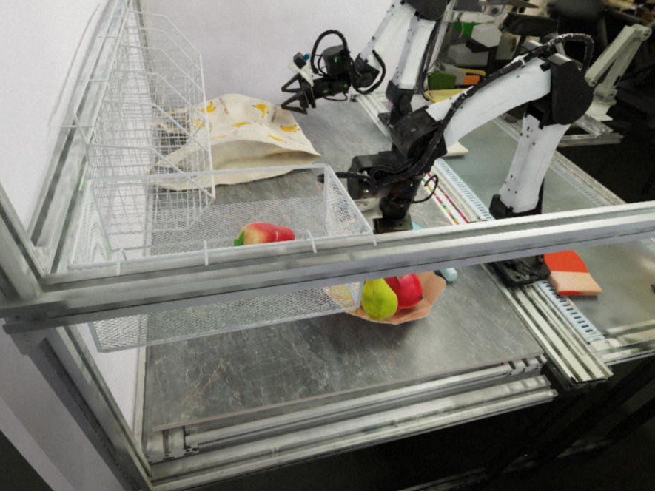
| depth at the white wire rack seen at column 119, row 82 | 70.3 cm |
| pixel column 258, row 179 range from camera | 109.3 cm |
| estimated 3D distance, the white mesh basket seen at column 97, row 244 to the white wire rack seen at column 119, row 82 | 43.0 cm |
| the white mesh basket seen at column 97, row 244 depth value | 41.3 cm |
| camera-to-pixel column 426, row 99 distance | 159.4 cm |
